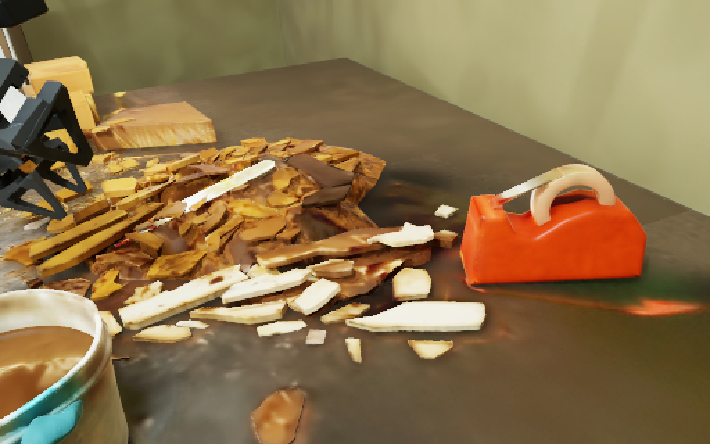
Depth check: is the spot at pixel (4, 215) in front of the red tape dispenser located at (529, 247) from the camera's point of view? Nope
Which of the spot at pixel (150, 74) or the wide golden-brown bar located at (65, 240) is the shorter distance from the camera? The wide golden-brown bar located at (65, 240)
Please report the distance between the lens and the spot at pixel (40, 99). About 42.2cm
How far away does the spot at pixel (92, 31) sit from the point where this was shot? About 241.9cm
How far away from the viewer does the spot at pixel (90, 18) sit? About 239.7cm
